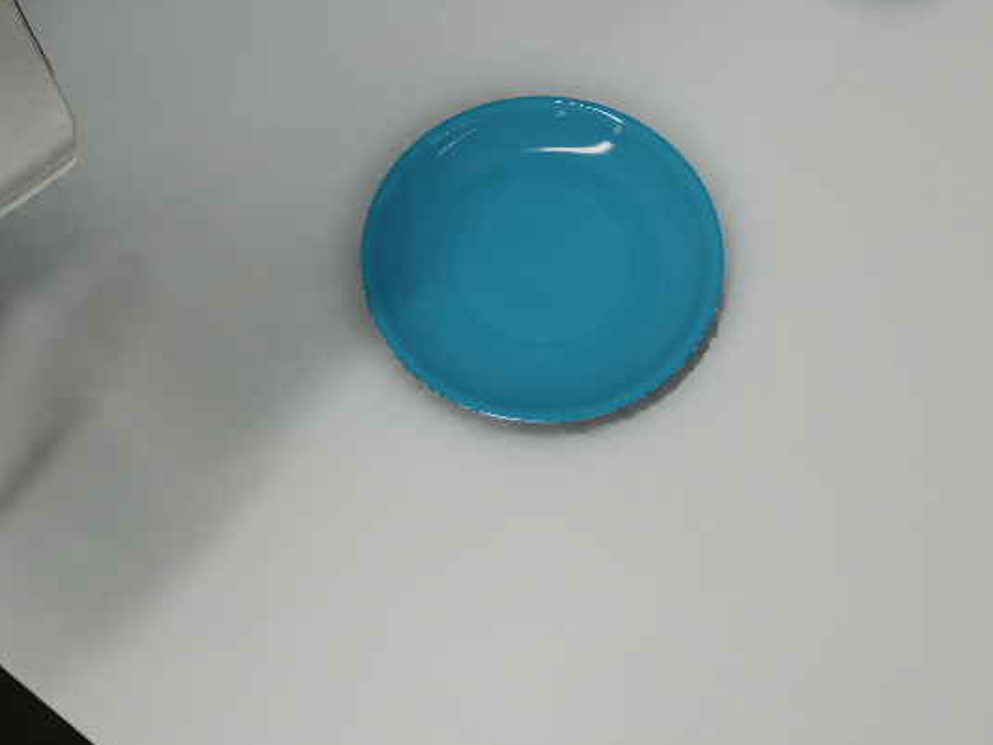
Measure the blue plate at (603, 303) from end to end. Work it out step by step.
Actual size ≈ 10.0 cm
Edges: (360, 259), (724, 259)
Apparent size = 724 - 360 = 364 px
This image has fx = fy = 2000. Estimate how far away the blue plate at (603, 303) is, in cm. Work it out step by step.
Distance = focal length × actual size / apparent size = 2000 × 10.0 / 364 = 54.9 cm
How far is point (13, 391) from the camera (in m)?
0.57
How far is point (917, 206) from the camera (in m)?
0.55
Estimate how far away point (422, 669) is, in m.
0.52
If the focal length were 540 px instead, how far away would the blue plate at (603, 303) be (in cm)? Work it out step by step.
Distance = focal length × actual size / apparent size = 540 × 10.0 / 364 = 14.8 cm
